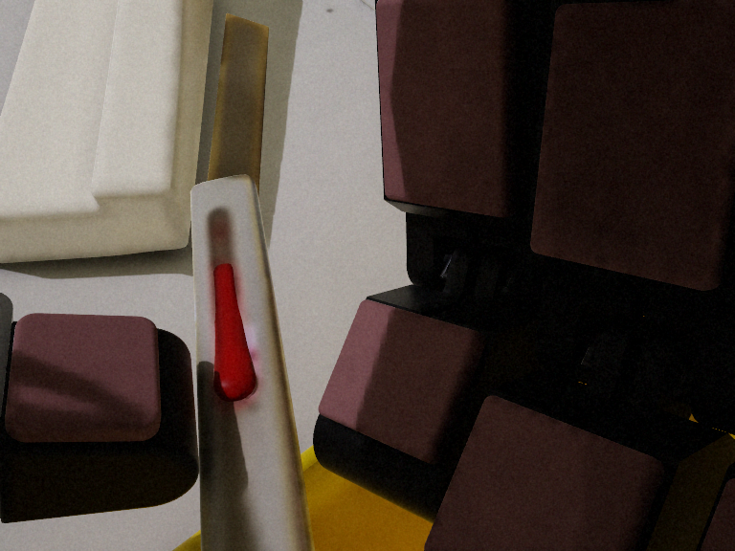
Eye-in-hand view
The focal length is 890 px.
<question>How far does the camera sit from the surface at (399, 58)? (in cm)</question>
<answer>12.5 cm</answer>
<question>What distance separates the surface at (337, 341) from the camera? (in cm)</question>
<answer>25.4 cm</answer>
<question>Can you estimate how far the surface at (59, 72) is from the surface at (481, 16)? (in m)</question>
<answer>0.210 m</answer>
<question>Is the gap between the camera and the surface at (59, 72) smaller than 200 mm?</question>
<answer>No</answer>
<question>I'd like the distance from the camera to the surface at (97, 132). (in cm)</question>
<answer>27.0 cm</answer>
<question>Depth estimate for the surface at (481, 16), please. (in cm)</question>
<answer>11.3 cm</answer>
